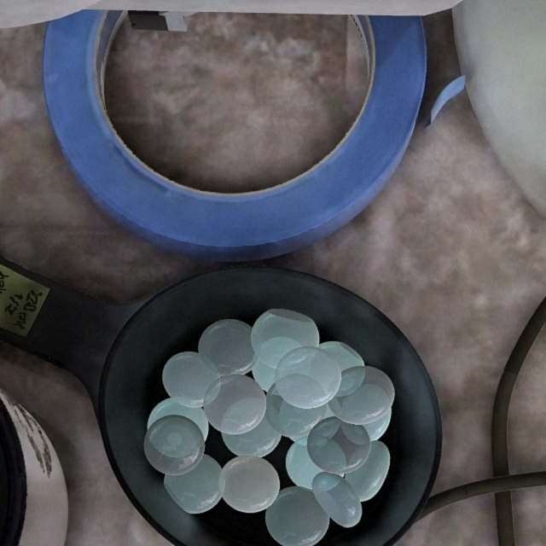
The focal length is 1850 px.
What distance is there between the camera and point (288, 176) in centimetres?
53.8

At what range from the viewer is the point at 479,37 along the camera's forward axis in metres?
0.527

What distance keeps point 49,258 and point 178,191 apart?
0.048 metres

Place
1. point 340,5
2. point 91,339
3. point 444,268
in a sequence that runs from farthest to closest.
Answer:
point 444,268, point 91,339, point 340,5

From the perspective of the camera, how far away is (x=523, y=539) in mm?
519

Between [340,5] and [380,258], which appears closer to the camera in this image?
[340,5]

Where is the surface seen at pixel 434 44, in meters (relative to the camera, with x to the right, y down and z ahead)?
(0.048, -0.067, 0.545)

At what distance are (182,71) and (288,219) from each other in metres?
0.064

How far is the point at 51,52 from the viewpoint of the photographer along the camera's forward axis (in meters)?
0.519

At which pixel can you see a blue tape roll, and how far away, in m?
(390, 38), 0.520 m

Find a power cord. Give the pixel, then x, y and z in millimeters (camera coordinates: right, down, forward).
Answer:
(498,434), at (63, 45, 519)

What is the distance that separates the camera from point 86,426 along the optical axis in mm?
526

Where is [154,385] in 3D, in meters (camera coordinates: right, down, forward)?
(-0.033, 0.032, 0.522)

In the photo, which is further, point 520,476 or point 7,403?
point 520,476

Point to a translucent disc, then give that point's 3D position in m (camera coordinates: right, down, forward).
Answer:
(299, 369), at (0.007, 0.026, 0.501)

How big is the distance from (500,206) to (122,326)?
0.393ft

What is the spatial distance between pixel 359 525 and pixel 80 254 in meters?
0.112

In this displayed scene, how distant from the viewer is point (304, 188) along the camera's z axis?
0.512 meters

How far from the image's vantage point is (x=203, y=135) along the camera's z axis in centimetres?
54.1

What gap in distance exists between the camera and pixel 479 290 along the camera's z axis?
53.2 cm
